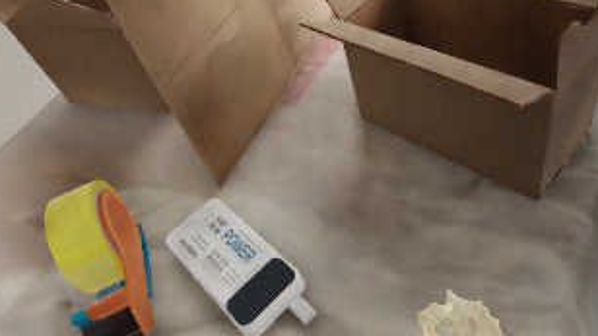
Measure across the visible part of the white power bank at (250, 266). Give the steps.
Real size ~ 6.8 cm
Edges: (213, 299), (272, 248)
Apparent size = sqrt((272 - 213)**2 + (299 - 248)**2) = 78 px
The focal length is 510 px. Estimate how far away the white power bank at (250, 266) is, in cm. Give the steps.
Distance = focal length * real size / apparent size = 510 * 6.8 / 78 = 44.5 cm
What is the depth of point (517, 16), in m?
0.46
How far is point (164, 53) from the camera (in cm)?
46.8
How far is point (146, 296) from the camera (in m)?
0.48
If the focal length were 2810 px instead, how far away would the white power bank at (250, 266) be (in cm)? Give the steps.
Distance = focal length * real size / apparent size = 2810 * 6.8 / 78 = 245.0 cm
